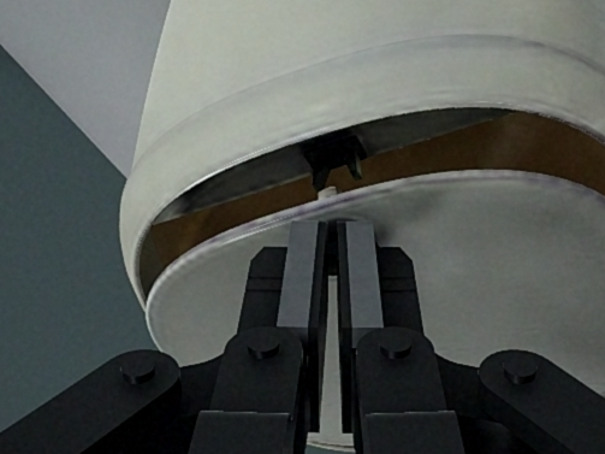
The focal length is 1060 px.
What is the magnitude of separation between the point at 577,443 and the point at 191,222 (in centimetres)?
17.6

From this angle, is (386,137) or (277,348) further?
(386,137)

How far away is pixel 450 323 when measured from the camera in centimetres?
23.8

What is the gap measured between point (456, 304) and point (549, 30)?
0.062 m

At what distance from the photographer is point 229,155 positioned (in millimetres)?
214

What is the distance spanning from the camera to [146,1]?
347 millimetres

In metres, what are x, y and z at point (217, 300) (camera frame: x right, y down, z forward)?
(-0.018, 0.016, 0.227)

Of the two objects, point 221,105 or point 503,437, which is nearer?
point 503,437

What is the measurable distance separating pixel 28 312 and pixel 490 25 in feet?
5.513

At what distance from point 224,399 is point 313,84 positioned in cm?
8.0

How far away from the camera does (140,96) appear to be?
1.239ft

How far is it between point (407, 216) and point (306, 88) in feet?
0.108

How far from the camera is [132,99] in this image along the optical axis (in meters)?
0.379

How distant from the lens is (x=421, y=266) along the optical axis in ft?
0.715

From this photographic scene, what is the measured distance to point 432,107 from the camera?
0.201 m

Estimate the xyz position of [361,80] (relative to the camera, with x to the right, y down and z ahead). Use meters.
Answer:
(0.012, -0.029, 0.207)

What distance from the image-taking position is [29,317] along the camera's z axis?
181.4 centimetres

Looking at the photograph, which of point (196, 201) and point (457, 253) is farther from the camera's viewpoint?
point (196, 201)

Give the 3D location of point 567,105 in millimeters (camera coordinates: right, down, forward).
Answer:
(51, -24, 204)

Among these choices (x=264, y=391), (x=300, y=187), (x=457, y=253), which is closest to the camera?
(x=264, y=391)

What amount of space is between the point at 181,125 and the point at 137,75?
0.151 metres

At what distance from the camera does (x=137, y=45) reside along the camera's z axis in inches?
14.19

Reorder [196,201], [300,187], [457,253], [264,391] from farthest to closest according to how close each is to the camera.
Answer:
[300,187]
[196,201]
[457,253]
[264,391]
